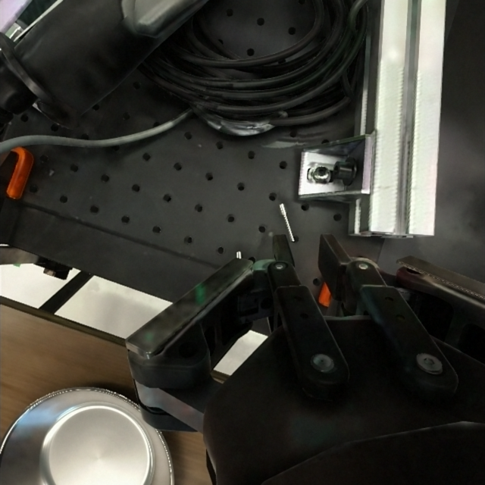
From the hand's current position, the surface at (255,95) is to the left.
The axial distance from the jaws to the surface at (146,23) is 4.6 centimetres.
The gripper is lined up with the surface at (274,4) once it moves 1.3 centimetres left and 14.8 centimetres up.
